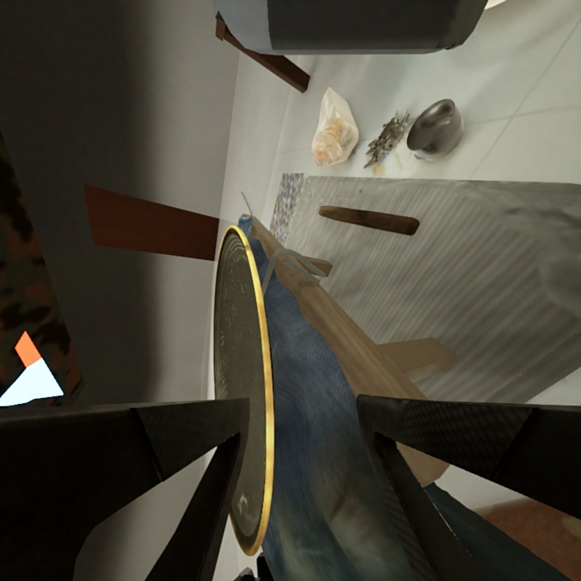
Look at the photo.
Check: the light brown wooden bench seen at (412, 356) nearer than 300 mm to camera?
yes

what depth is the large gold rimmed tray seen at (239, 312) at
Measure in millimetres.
279 mm

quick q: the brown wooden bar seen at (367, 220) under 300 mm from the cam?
no

